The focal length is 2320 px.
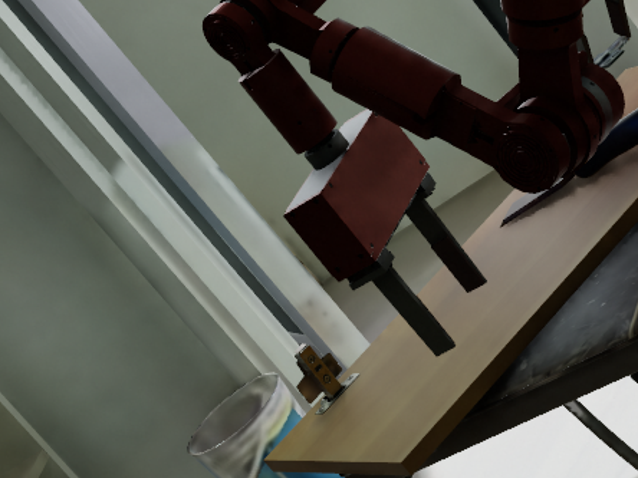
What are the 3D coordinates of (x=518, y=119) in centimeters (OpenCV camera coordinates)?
(15.7, -9.4, 182.6)

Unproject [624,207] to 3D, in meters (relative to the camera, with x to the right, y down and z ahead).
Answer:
(0.300, -0.031, 2.272)

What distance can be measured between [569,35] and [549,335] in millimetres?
459

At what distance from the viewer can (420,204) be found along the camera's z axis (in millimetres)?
1993

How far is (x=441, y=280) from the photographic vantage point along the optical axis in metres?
2.47

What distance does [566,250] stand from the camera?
2.29m

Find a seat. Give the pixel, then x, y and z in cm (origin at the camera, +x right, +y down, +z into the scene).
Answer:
(589, 358), at (24.7, 10.9, 210.4)

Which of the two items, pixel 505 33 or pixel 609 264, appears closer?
pixel 609 264

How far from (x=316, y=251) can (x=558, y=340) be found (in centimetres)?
36.8

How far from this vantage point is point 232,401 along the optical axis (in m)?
3.69

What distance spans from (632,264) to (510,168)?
39.1 centimetres

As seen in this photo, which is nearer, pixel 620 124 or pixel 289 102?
pixel 289 102

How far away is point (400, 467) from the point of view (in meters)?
2.14

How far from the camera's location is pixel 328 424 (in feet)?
7.71

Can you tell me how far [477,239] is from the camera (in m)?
2.50

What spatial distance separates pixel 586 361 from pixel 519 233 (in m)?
0.34

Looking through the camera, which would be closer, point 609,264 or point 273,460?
point 609,264

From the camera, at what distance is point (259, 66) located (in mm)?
1900
